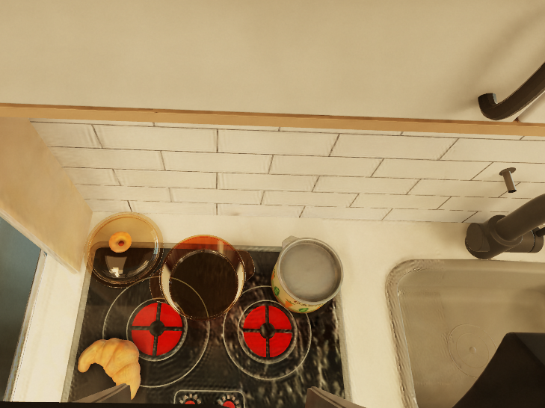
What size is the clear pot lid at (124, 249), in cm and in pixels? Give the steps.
True size ≈ 8.8 cm
Edge pixels: (83, 249), (163, 249)
Apparent size = 163 − 83 = 80 px
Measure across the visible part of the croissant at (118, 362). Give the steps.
True size ≈ 5.6 cm
Edge pixels: (88, 347), (139, 374)
Apparent size = √((139 − 88)² + (374 − 347)²) = 58 px
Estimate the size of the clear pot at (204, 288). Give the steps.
True size ≈ 8.6 cm
Edge pixels: (180, 314), (222, 239)
Apparent size = √((222 − 180)² + (314 − 239)²) = 86 px
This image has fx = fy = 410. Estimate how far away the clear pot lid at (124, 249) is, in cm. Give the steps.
Depth = focal length × true size / apparent size = 410 × 8.8 / 80 = 45.1 cm
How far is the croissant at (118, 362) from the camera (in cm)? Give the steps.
Depth = focal length × true size / apparent size = 410 × 5.6 / 58 = 39.6 cm
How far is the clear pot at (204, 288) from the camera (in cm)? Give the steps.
Depth = focal length × true size / apparent size = 410 × 8.6 / 86 = 41.0 cm
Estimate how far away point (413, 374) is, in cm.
48.4
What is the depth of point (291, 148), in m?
0.356
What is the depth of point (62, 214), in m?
0.399
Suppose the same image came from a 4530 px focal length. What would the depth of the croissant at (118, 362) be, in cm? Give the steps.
Depth = focal length × true size / apparent size = 4530 × 5.6 / 58 = 437.4 cm
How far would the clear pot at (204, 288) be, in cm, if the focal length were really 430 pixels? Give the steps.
Depth = focal length × true size / apparent size = 430 × 8.6 / 86 = 43.0 cm
